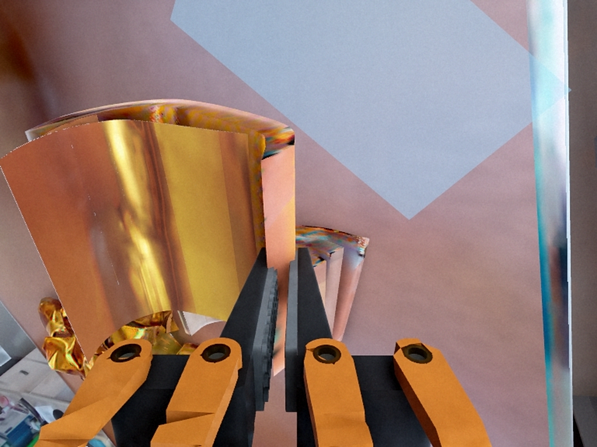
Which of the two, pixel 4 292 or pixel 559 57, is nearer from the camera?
pixel 559 57

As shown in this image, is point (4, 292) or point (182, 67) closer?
point (182, 67)

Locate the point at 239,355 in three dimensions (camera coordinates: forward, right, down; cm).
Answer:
(7.2, -1.2, 2.8)

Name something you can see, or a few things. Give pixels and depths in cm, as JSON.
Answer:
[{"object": "curved gold sheet", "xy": [179, 230], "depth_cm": 15.6}]

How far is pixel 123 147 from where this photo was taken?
0.457 ft

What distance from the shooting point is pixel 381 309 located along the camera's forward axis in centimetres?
27.5

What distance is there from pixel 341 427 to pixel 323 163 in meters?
0.195

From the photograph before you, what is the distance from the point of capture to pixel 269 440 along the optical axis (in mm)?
456

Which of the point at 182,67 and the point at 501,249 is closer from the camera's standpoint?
the point at 501,249

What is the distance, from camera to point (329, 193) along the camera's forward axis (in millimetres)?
244

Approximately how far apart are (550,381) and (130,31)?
0.395 metres

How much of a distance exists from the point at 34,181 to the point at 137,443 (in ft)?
0.346

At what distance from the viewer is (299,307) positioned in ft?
0.320

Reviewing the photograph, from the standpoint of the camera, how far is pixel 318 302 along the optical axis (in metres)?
0.100

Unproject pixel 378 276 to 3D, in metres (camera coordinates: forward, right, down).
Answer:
(0.261, 0.062, 0.041)

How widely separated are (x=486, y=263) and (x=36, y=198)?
9.61 inches

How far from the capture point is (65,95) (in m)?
0.301

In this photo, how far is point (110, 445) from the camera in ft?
5.260
